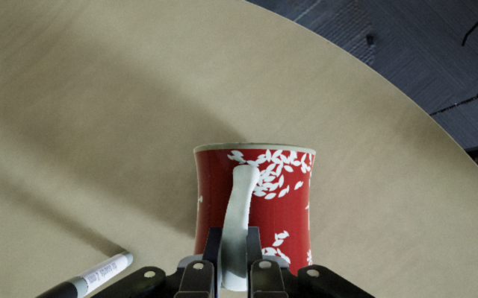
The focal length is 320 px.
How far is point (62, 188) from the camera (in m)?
0.296
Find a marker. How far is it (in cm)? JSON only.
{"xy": [86, 284], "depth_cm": 20.1}
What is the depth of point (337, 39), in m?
1.079
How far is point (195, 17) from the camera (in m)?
0.318
